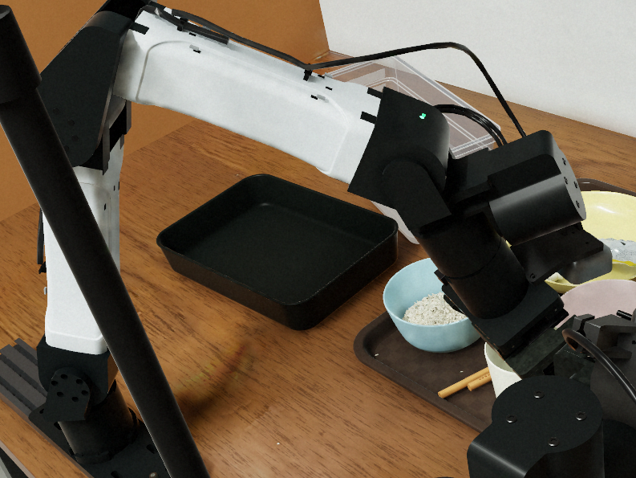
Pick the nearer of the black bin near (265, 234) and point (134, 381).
point (134, 381)
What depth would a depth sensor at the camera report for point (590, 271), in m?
0.774m
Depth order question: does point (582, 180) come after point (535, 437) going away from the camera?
yes
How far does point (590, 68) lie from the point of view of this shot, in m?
1.272m
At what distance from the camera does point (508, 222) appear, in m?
0.696m
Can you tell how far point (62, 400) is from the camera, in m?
0.863m
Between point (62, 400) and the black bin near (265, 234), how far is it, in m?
0.446m
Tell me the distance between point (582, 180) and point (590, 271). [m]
0.425m
